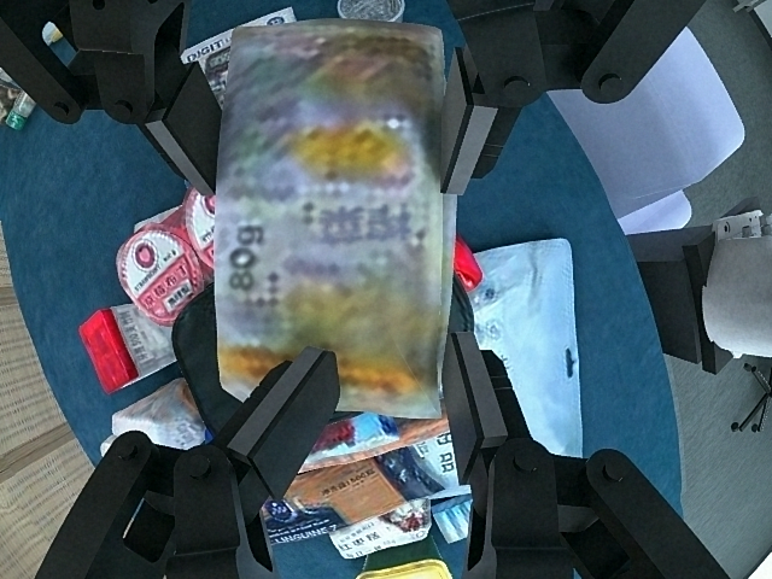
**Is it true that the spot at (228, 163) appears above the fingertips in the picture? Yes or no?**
Yes.

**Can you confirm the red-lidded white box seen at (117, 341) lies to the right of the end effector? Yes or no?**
No.

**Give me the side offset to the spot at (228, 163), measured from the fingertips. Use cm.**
4.4 cm to the left.

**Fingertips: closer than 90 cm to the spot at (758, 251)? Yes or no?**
Yes.

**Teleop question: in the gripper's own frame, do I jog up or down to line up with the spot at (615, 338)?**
Down.

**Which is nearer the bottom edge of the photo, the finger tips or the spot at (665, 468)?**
The spot at (665, 468).

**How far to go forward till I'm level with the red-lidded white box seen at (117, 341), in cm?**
~9.1 cm.

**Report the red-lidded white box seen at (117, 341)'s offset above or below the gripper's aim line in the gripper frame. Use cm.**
7.8 cm down.

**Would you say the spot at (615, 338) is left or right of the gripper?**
Right.

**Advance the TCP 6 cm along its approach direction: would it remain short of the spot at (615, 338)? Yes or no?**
Yes.

